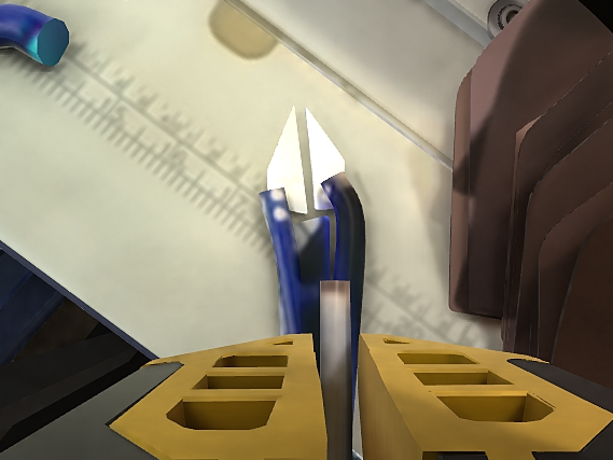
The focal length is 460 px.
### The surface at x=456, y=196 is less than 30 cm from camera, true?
Yes.

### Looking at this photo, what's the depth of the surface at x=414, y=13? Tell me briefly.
16.3 cm from the camera.

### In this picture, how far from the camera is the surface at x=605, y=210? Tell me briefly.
Roughly 11.9 cm from the viewpoint.

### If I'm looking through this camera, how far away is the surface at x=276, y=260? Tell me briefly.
Looks like 14.8 cm.

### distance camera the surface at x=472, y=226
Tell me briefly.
14.2 cm.

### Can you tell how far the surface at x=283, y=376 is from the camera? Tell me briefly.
Approximately 6.2 cm.

